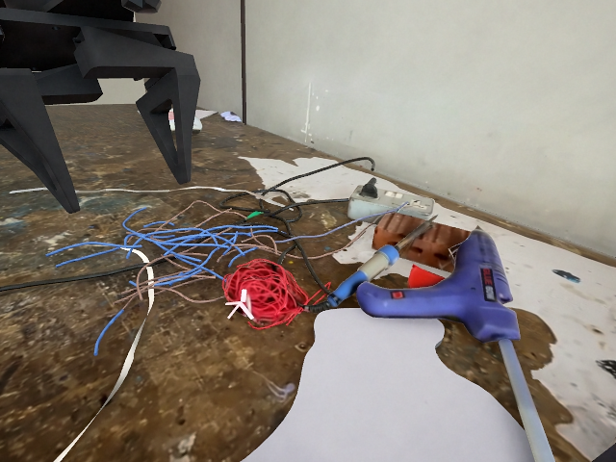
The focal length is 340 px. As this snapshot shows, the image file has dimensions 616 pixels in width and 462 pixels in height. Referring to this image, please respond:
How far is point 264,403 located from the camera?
27.5cm

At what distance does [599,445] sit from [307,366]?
0.234 m

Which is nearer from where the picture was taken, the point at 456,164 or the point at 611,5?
the point at 611,5

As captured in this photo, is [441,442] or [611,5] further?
[611,5]

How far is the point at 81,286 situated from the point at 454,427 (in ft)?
1.320

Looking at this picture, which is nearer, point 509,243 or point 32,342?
point 32,342

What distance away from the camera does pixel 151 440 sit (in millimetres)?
244

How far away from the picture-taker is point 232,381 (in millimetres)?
292

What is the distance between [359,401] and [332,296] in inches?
4.87

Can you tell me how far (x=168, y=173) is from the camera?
0.746 m

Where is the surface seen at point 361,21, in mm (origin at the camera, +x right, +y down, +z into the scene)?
(126, -494, 803)

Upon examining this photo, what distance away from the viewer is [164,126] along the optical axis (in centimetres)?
27.1

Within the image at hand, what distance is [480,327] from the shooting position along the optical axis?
33.5cm

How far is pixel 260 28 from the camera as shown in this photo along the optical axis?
110.5cm

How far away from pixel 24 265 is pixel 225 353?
0.297 metres

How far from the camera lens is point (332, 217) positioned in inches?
23.81

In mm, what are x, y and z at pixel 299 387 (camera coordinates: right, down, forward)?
(-7, 130, 283)
